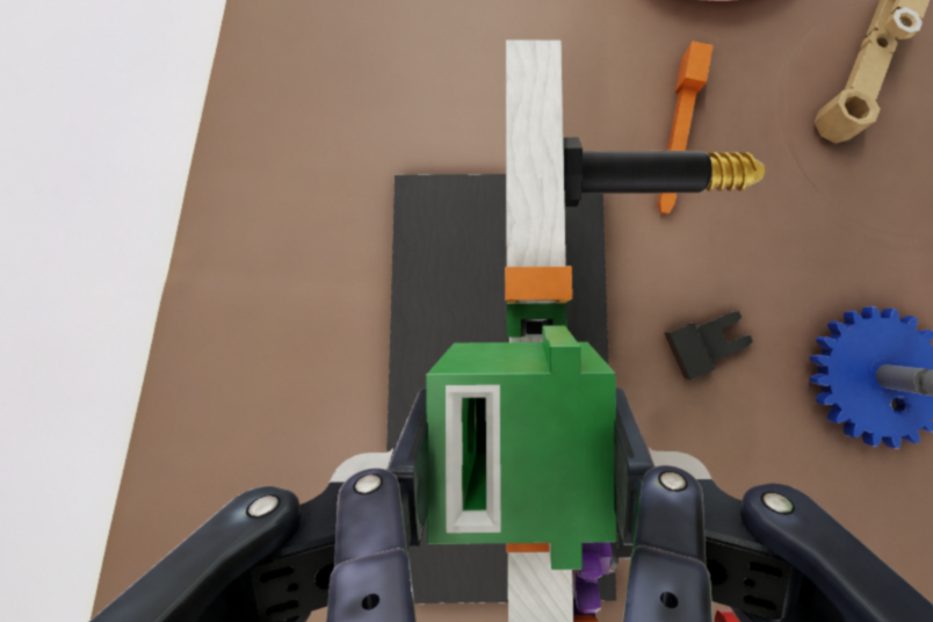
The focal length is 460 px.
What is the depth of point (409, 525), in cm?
10.3
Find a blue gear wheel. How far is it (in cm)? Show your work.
Position in the image: (855, 353)
Endpoints: (830, 336), (932, 418)
Apparent size = √((932 - 830)² + (418 - 336)²) = 131 px
Physical size ≈ 9.5 cm
Depth = focal length × physical size / apparent size = 460 × 9.5 / 131 = 33.4 cm
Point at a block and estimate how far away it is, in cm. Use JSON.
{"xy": [494, 413], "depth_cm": 11.8}
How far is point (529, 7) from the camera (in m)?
0.414
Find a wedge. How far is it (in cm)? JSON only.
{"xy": [691, 66], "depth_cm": 38.0}
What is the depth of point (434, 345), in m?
0.354
